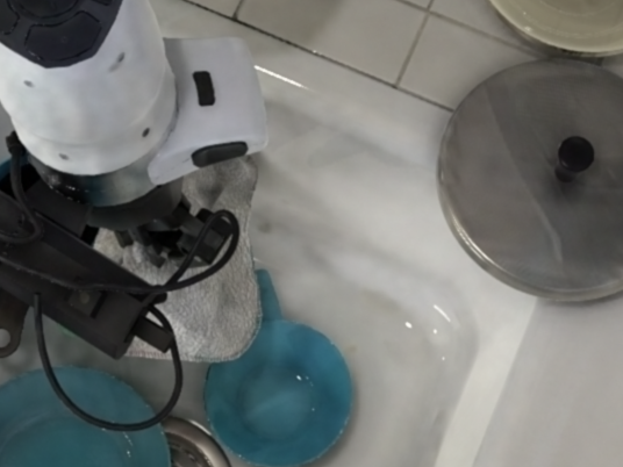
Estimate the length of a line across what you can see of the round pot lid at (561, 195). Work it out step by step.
Real size ≈ 15.5 cm
Edge pixels: (561, 59), (561, 300)
Apparent size = 300 − 59 = 241 px
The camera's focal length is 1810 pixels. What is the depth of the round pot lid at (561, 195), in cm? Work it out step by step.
Depth = focal length × real size / apparent size = 1810 × 15.5 / 241 = 116.4 cm
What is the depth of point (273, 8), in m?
1.152
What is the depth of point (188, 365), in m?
1.262
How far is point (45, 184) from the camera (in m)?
0.986
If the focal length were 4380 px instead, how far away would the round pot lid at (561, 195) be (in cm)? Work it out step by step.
Depth = focal length × real size / apparent size = 4380 × 15.5 / 241 = 281.7 cm
